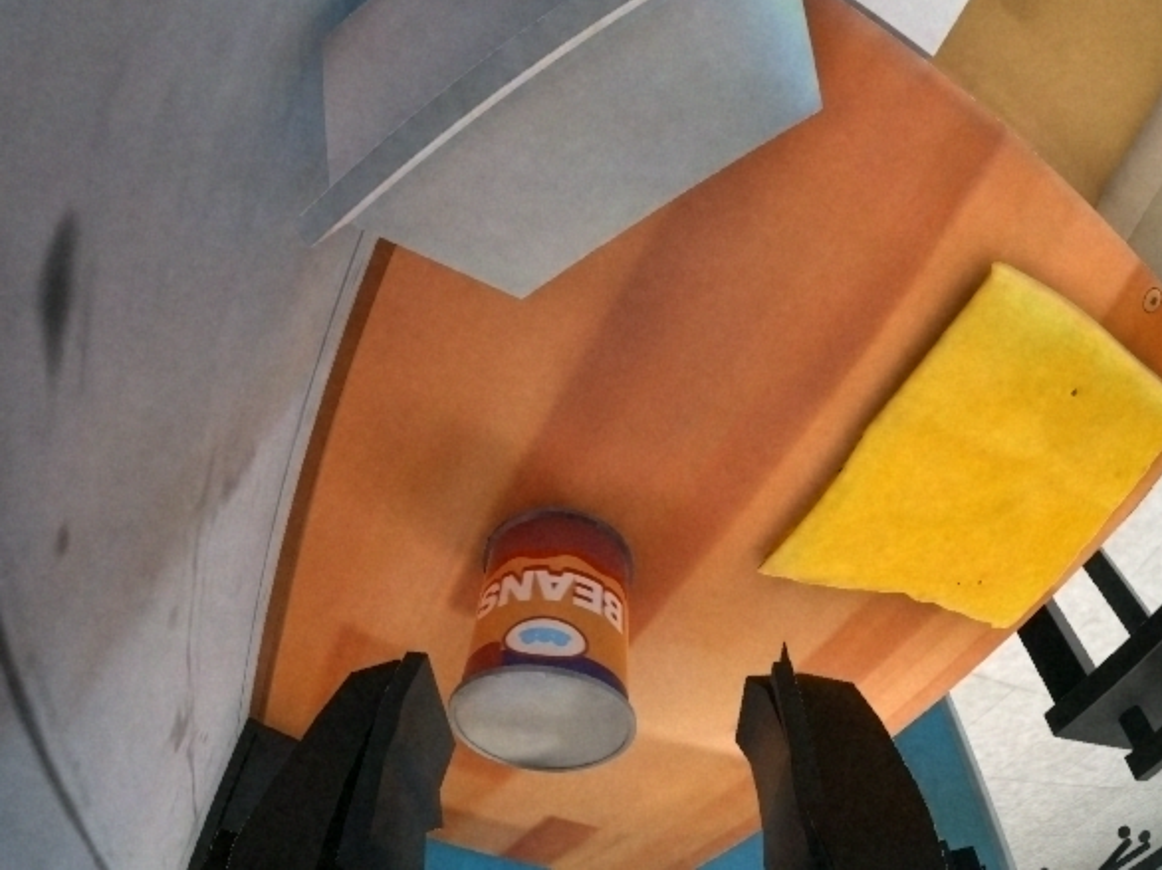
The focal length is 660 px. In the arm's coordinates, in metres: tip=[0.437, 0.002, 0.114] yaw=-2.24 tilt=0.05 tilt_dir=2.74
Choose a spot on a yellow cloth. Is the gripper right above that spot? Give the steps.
Yellow cloth: at (978, 456)
Going straight down, the gripper lands at: (608, 432)
Error right in the picture ≈ 0.104 m
Error up in the picture ≈ -0.006 m
Picture right, in the arm's axes = (cos(yaw), sin(yaw)) = (cos(-2.24), sin(-2.24)) = (-0.620, -0.784)
Picture up, in the arm's axes = (-sin(yaw), cos(yaw)) = (0.784, -0.620)
Move = error right * picture right + error up * picture up = 0.104 * (-0.620, -0.784) + (-0.006) * (0.784, -0.620) = (-0.069, -0.078) m
Target = tip + move = (0.437, 0.002) + (-0.069, -0.078) = (0.368, -0.076) m
Length of the move = sqrt((-0.069)^2 + (-0.078)^2) = 0.104 m
Lined up (within 0.02 m)? 0.104 >= 0.02, so no
